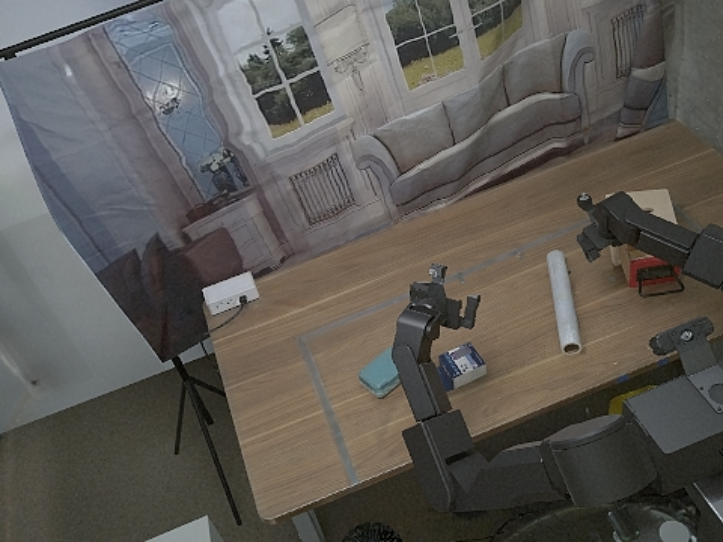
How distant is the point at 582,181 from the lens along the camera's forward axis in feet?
7.628

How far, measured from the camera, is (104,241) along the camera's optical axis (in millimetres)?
2046

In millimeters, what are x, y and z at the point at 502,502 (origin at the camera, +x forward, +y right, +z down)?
(1417, 241, 396)

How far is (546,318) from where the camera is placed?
6.551 feet

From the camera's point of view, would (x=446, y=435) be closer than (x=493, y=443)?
Yes

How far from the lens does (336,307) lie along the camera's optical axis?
2.159m

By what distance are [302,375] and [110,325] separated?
1.351 meters

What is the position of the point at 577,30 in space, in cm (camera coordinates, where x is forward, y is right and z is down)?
(214.4, 55.8, -62.1)

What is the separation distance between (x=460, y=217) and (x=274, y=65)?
0.715 metres

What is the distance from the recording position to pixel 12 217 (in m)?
2.709

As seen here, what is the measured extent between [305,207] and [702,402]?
1213 mm

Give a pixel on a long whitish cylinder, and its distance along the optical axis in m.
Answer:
[567,318], 1.925 m

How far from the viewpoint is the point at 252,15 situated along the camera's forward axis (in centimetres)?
179.8

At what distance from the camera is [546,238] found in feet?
7.188

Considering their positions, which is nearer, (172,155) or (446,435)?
(446,435)

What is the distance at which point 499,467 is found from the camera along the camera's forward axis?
140.7cm

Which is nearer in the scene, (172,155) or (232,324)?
(172,155)

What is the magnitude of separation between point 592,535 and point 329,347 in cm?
83.5

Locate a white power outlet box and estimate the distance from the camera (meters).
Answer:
(223, 297), 2.201 meters
